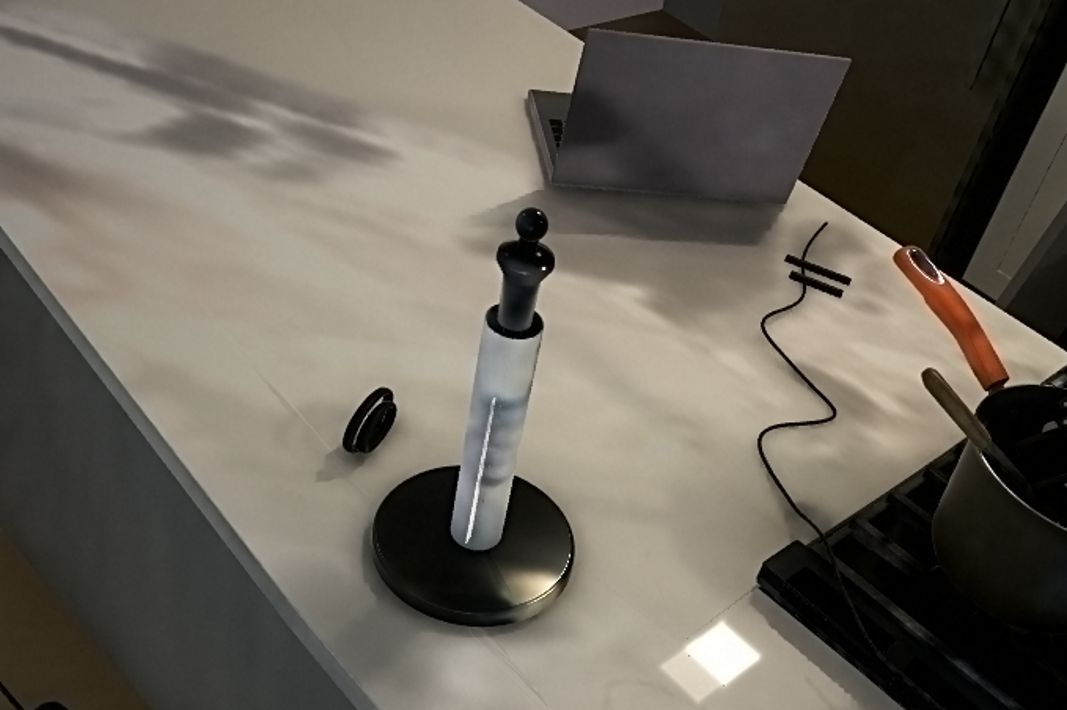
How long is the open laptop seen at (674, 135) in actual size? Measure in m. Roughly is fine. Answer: 0.37 metres
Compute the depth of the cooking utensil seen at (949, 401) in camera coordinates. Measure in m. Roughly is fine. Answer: 0.92 metres
